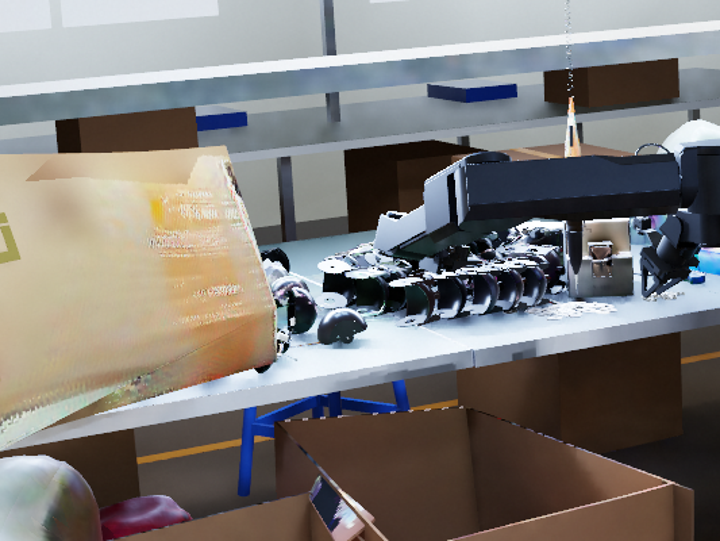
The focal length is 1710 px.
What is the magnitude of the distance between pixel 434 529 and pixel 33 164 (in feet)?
3.30

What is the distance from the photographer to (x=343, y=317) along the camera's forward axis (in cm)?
304.0

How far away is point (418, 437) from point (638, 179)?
0.73m

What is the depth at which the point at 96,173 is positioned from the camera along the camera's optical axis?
2757 mm

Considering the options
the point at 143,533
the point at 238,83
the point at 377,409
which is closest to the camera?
the point at 143,533

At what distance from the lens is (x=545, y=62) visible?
147.41 inches

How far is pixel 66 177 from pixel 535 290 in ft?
3.27

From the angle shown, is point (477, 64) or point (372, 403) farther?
point (372, 403)

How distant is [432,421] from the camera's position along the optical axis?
10.087 ft

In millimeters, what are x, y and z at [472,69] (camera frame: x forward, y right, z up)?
(3674, 242, 432)

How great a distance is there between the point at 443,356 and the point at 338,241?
3.835ft

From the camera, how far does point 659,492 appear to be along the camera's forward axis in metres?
2.56

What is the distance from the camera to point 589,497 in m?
2.77

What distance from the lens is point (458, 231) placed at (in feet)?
8.74

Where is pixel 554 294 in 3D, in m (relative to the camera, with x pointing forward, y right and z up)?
(3.330, 0.380, -0.046)

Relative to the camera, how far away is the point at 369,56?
3.52 meters

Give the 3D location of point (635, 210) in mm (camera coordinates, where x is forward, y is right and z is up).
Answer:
(2602, 421, 92)

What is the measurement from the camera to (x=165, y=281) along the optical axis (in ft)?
9.05

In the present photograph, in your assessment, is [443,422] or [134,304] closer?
[134,304]

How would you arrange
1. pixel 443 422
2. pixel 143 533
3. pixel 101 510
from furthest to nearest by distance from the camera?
1. pixel 443 422
2. pixel 101 510
3. pixel 143 533

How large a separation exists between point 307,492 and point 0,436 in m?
0.50

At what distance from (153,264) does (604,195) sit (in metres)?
0.73

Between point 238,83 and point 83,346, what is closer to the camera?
point 83,346
